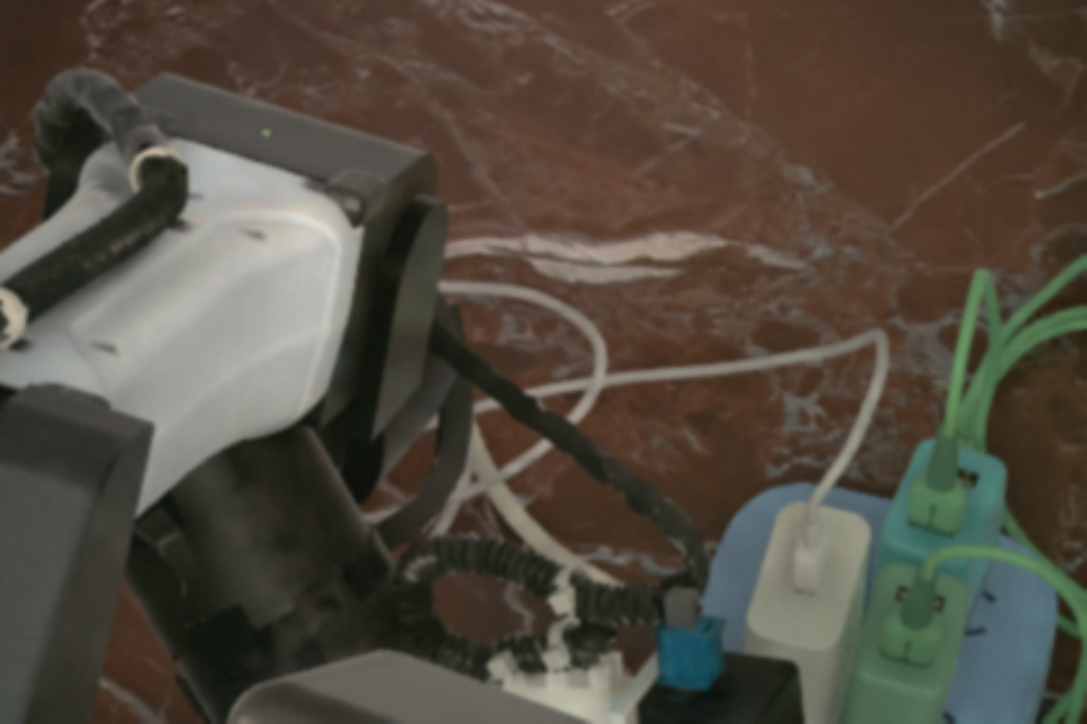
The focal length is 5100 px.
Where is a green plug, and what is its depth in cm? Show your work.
Location: (921, 645)
Edges: (858, 639), (955, 663)
Size in the image = sqrt((955 - 858)**2 + (663 - 639)**2) = 100 px
Real size ~ 2.7 cm
Depth = focal length * real size / size in the image = 5100 * 2.7 / 100 = 137.7 cm
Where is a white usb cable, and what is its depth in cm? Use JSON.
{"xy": [600, 350], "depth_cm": 145.5}
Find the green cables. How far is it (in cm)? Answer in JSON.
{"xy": [975, 422], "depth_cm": 144.3}
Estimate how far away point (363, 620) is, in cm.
121.4
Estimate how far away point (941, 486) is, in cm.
136.6
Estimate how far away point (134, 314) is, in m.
1.048
